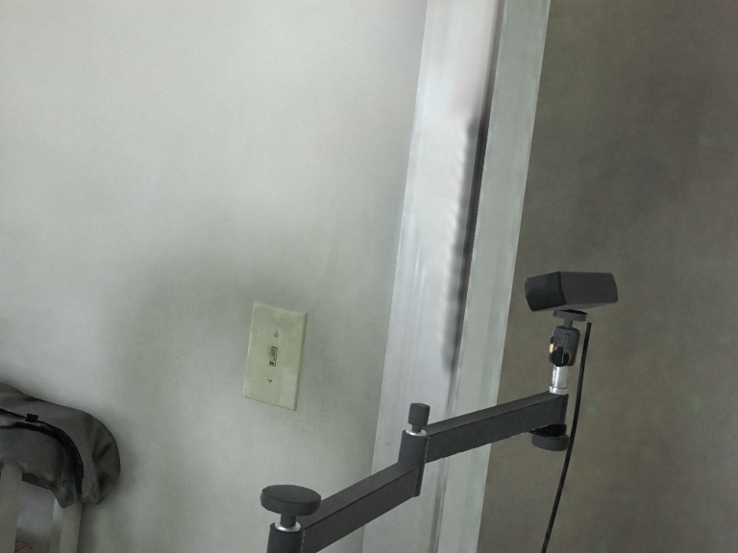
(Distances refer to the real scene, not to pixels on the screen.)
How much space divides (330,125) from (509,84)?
0.226m

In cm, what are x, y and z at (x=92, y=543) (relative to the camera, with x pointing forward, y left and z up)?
(154.6, 38.9, -37.7)

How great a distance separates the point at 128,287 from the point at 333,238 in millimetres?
328

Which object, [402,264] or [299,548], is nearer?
[299,548]

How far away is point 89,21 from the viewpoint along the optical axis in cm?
149.3

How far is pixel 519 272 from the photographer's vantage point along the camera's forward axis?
246.2cm

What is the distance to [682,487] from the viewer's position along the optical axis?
2324 millimetres

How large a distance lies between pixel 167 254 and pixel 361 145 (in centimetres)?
32.2

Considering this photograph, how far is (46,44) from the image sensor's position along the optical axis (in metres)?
1.531

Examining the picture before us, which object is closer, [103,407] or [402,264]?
[402,264]

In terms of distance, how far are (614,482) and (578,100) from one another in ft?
2.741

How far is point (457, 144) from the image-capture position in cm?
123.3

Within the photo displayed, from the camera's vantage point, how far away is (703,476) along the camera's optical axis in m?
2.302

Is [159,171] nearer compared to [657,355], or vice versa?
[159,171]

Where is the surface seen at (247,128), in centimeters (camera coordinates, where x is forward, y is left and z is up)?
(138.6, 15.4, 18.8)

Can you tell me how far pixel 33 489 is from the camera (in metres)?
1.592

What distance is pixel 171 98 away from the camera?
1438 mm

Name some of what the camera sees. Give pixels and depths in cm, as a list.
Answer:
- dark grey jacket (39,430): 143.0 cm
- light switch (283,386): 137.8 cm
